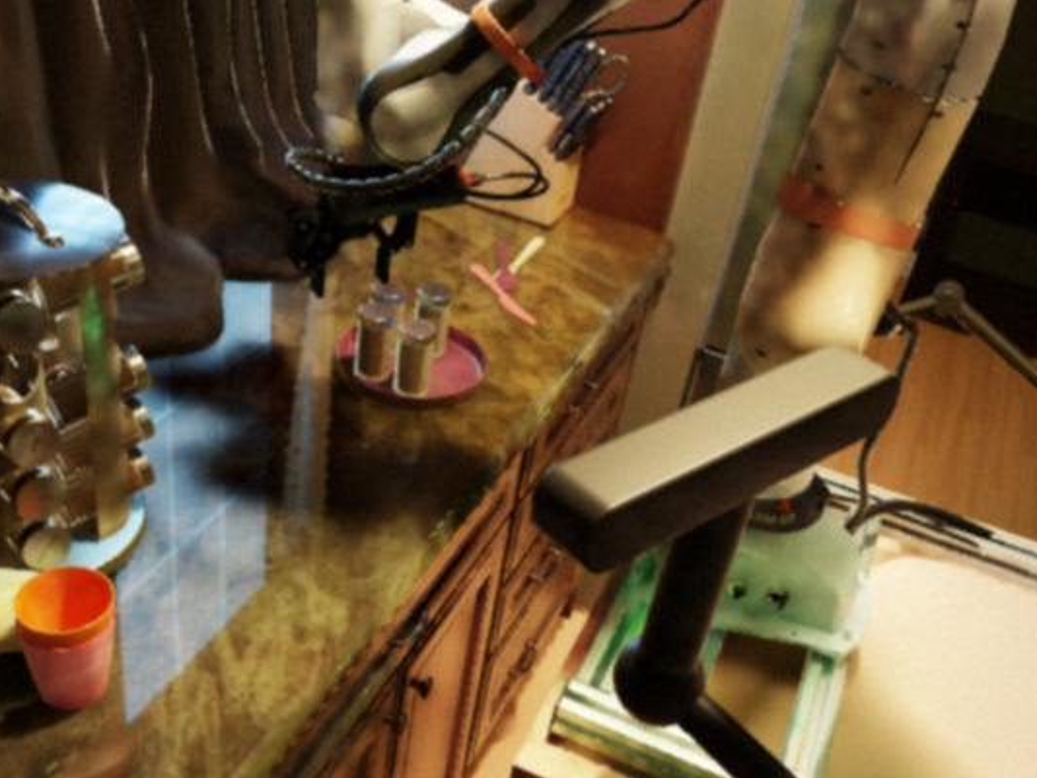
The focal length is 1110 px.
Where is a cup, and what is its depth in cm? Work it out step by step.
Pixel: (80, 609)
Opposite edges: (14, 607), (112, 607)
Apparent size = 112 - 14 = 98 px
Real size ≈ 7.6 cm
Depth = focal length × real size / apparent size = 1110 × 7.6 / 98 = 86.1 cm
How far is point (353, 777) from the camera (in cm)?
130.1
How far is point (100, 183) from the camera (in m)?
1.367
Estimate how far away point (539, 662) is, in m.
2.270
